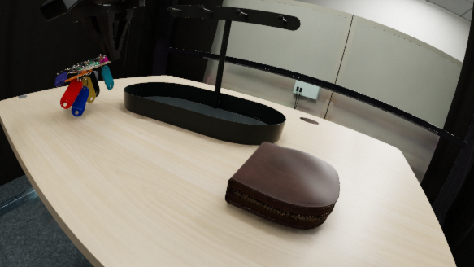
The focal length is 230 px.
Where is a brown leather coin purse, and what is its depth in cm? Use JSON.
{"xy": [314, 196], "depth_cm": 16.8}
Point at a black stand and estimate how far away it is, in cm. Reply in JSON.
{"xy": [215, 107], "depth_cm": 43.2}
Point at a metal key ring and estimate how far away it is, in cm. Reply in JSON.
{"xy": [82, 93], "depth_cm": 27.0}
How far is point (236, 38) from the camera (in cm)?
160.1
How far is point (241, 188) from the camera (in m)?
0.173
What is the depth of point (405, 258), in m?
0.161
